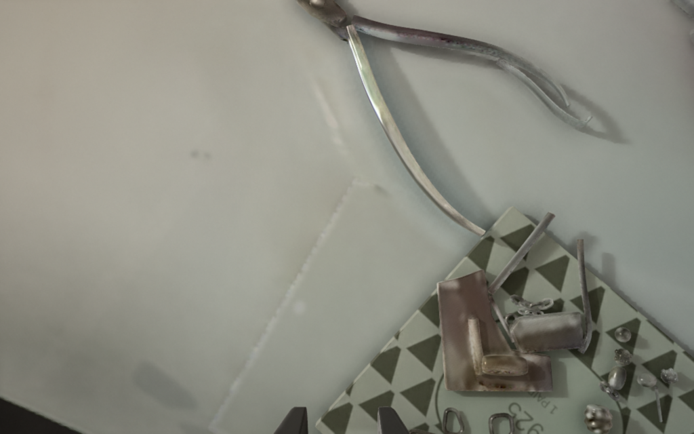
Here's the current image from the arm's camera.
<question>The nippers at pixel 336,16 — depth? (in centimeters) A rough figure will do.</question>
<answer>16 cm</answer>
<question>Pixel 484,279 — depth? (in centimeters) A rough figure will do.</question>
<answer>16 cm</answer>
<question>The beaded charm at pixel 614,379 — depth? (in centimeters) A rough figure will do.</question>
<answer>15 cm</answer>
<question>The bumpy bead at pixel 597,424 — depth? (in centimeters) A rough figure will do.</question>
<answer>15 cm</answer>
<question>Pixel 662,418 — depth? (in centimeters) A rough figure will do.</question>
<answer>15 cm</answer>
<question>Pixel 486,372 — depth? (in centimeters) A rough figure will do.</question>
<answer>15 cm</answer>
